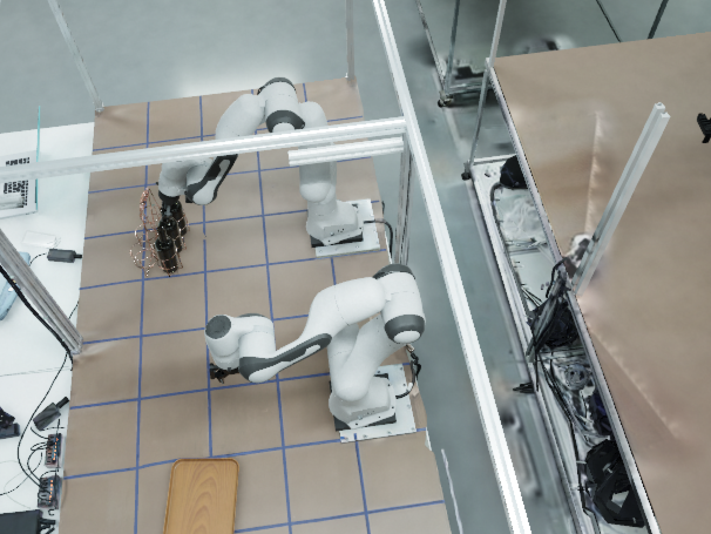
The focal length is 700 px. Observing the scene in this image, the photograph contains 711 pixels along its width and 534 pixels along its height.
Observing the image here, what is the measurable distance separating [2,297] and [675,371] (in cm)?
248.6

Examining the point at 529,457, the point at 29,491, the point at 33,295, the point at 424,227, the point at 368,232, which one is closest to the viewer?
the point at 33,295

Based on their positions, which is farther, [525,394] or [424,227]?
[424,227]

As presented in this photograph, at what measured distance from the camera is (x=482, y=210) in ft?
12.031

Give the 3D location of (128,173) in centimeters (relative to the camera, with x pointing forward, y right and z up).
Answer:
(295.3, -96.8, 40.0)

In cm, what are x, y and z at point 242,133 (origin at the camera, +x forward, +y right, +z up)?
(218.6, -35.6, 42.1)

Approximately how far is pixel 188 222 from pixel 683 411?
193.6 centimetres

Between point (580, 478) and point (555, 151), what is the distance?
135.6 cm

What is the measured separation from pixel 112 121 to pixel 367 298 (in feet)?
6.361

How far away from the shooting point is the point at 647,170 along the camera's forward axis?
290.7 cm

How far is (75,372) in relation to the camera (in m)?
2.452

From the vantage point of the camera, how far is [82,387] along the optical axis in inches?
95.29

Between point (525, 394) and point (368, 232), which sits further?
point (525, 394)

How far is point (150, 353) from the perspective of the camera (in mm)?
2487

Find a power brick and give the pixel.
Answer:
[22, 527]

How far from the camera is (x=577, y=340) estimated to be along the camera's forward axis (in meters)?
3.254

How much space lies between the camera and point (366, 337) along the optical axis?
76.17 inches

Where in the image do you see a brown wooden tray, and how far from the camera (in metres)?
(201,526), 2.160 metres

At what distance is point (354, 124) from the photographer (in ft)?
5.864
